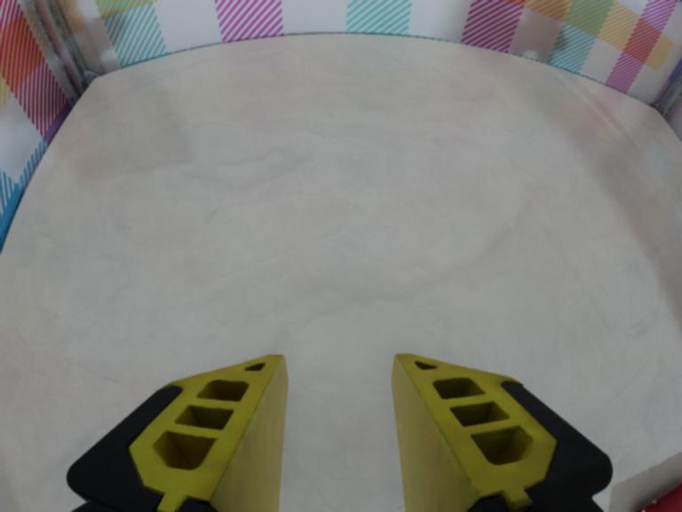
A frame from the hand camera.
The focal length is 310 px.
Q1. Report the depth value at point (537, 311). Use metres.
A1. 0.174

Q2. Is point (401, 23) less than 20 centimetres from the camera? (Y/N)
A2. N

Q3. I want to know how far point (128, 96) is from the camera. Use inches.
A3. 10.6

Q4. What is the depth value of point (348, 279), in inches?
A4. 7.1

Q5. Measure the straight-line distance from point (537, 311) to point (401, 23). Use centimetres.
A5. 40.4

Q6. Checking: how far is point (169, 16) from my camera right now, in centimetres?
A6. 28.6

